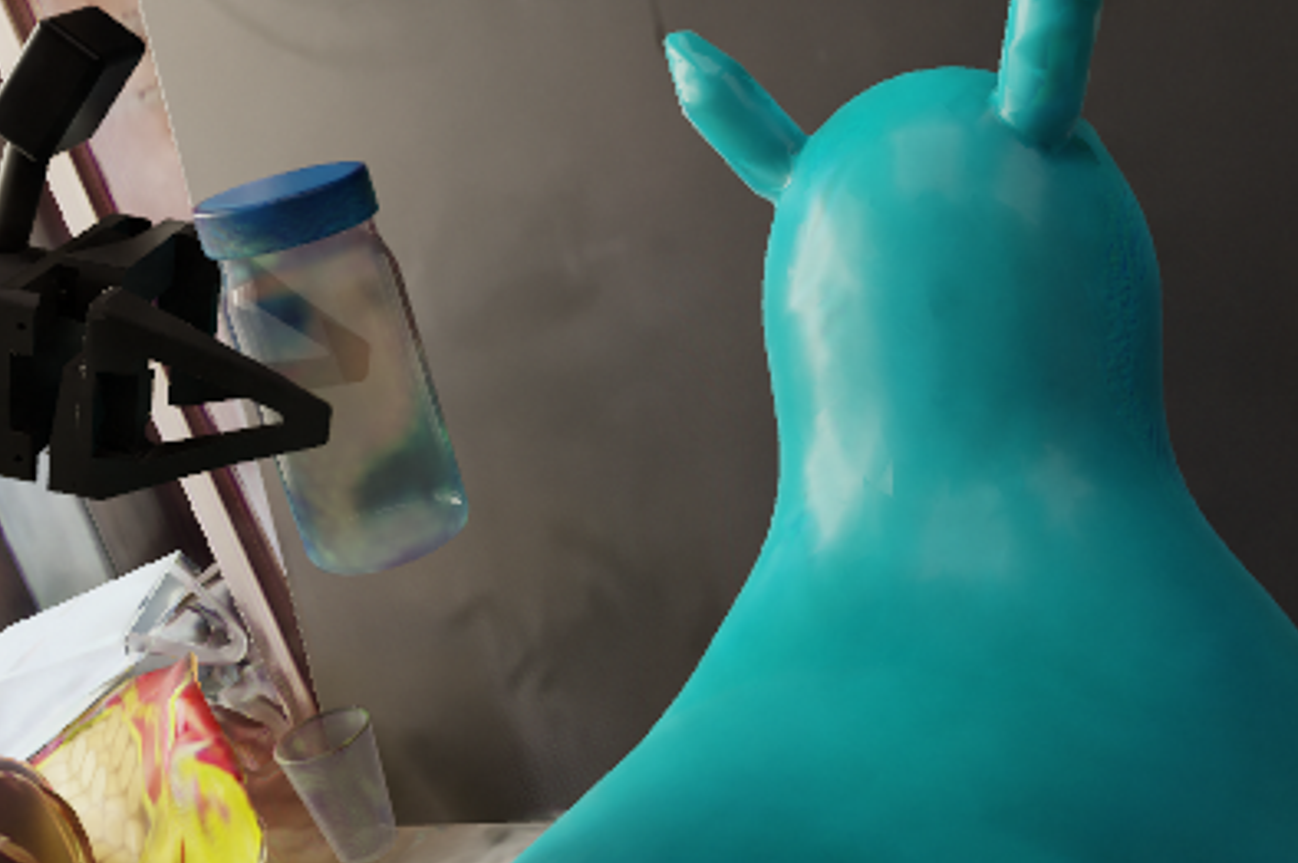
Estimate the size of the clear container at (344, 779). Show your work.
Actual span ≈ 10.3 cm
Edges: (309, 718), (391, 845)
Apparent span = sqrt((391 - 309)^2 + (845 - 718)^2) = 151 px
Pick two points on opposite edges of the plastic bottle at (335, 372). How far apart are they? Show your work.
Actual span ≈ 11.2 cm
Edges: (299, 247), (392, 566)
Apparent span = sqrt((392 - 299)^2 + (566 - 247)^2) = 332 px
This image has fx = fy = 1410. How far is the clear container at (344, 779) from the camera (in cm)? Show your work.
Depth = focal length * actual span / apparent span = 1410 * 10.3 / 151 = 96.2 cm
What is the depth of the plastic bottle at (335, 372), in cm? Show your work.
Depth = focal length * actual span / apparent span = 1410 * 11.2 / 332 = 47.6 cm
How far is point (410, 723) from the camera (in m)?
0.959
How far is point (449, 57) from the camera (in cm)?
84.5
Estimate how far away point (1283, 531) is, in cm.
71.3
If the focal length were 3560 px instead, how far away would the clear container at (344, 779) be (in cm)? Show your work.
Depth = focal length * actual span / apparent span = 3560 * 10.3 / 151 = 242.8 cm
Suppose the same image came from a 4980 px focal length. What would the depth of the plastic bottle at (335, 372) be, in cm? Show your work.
Depth = focal length * actual span / apparent span = 4980 * 11.2 / 332 = 168.0 cm
